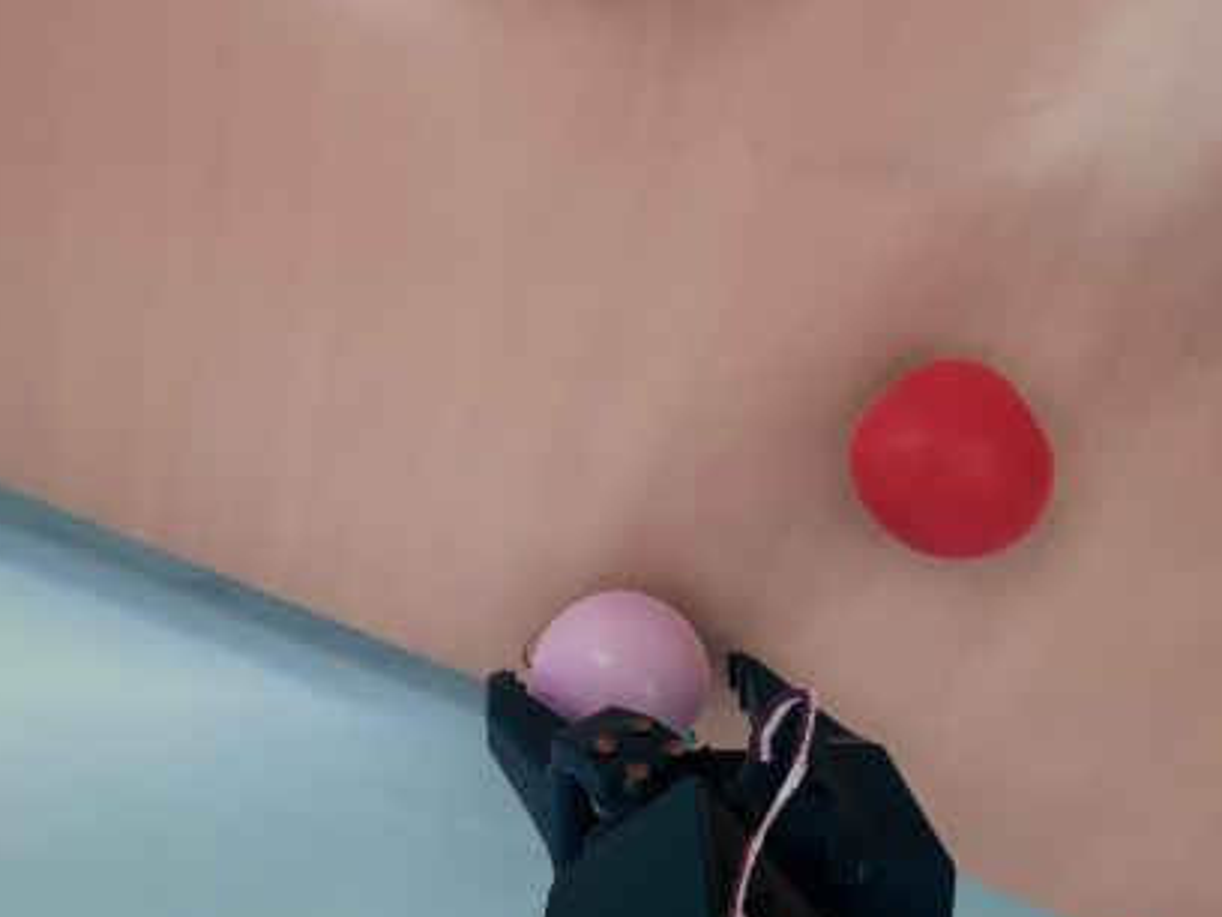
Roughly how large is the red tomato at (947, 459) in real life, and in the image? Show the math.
True size ≈ 4.8 cm
Edges: (895, 380), (1006, 548)
Size in pixels = √((1006 - 895)² + (548 - 380)²) = 201 px
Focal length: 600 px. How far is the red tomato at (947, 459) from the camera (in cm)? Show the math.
Distance = focal length × true size / size in pixels = 600 × 4.8 / 201 = 14.3 cm
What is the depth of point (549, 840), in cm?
13.4
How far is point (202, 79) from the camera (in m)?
0.18
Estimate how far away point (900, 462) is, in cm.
13.9
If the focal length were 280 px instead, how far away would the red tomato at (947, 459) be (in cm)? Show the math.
Distance = focal length × true size / size in pixels = 280 × 4.8 / 201 = 6.7 cm
